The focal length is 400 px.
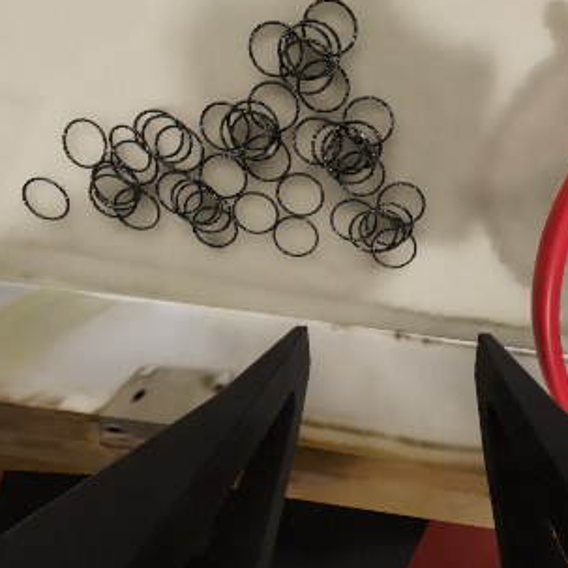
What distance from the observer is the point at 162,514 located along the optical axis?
0.060 metres

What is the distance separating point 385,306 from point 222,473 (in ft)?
0.404

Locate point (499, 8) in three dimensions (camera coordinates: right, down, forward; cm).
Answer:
(7.0, -8.9, 9.9)

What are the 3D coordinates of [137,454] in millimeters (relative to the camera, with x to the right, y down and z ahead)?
(-17, 20, 70)

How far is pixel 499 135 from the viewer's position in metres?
0.123

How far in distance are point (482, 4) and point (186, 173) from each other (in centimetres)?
12.6

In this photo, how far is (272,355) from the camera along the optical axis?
0.096 meters

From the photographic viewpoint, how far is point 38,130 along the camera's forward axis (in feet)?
0.570

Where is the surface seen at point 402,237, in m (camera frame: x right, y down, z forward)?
(0.051, -0.021, 0.159)

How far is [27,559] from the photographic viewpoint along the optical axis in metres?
0.057

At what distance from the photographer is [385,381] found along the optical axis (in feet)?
0.547

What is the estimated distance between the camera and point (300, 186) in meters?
0.158

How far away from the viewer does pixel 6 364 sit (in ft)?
0.589

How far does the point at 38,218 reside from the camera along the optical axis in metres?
0.199
